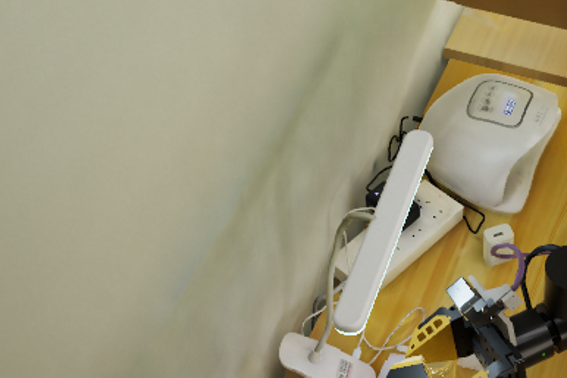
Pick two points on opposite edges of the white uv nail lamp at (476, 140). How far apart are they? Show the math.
True span ≈ 18.2 cm
Edges: (455, 192), (504, 75)
Span in the image = √((504 − 455)² + (192 − 75)²) = 127 px
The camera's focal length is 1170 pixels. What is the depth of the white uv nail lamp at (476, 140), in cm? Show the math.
Distance from the camera = focal length × true span / span in the image = 1170 × 18.2 / 127 = 167.7 cm
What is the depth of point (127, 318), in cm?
104.7
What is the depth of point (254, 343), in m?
1.370
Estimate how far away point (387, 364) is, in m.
1.446
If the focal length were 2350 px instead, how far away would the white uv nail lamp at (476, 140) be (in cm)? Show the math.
Distance from the camera = focal length × true span / span in the image = 2350 × 18.2 / 127 = 336.8 cm
